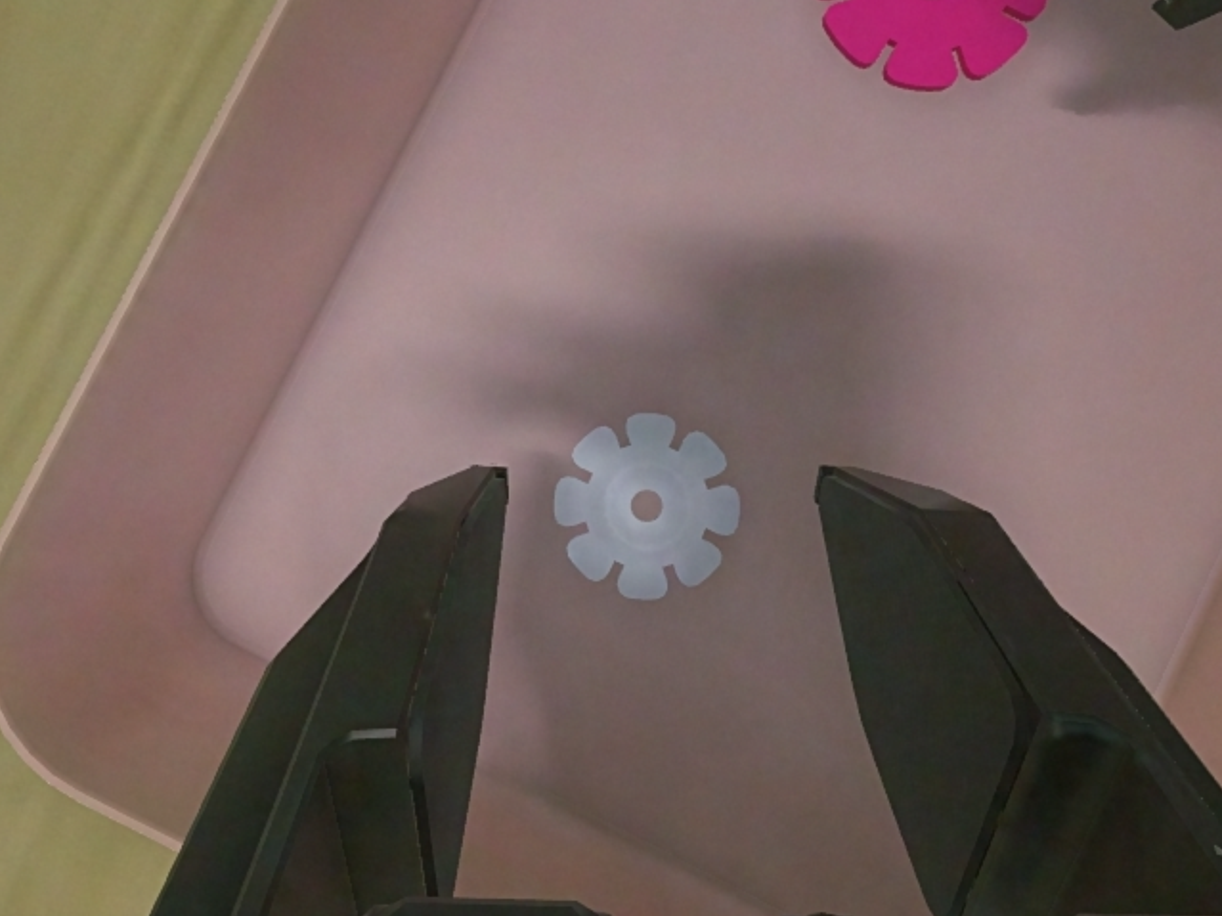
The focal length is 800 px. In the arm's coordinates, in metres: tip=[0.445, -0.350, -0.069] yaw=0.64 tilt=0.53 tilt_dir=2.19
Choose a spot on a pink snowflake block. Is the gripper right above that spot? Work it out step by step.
Pink snowflake block: at (911, 20)
Where the gripper would land: (654, 473)
Offset right in the image: about 0.045 m
Offset up in the image: about 0.082 m
Image right, in the arm's axes = (cos(yaw), sin(yaw)) = (cos(0.64), sin(0.64)) = (0.802, 0.597)
Image up, in the arm's axes = (-sin(yaw), cos(yaw)) = (-0.597, 0.802)
Move = offset right * image right + offset up * image up = 0.045 * (0.802, 0.597) + 0.082 * (-0.597, 0.802) = (-0.013, 0.093) m
Goal = tip + move = (0.445, -0.350) + (-0.013, 0.093) = (0.432, -0.257) m
Distance to move = sqrt((-0.013)^2 + 0.093^2) = 0.094 m
Lined up (within 0.02 m)? 0.094 >= 0.02, so no
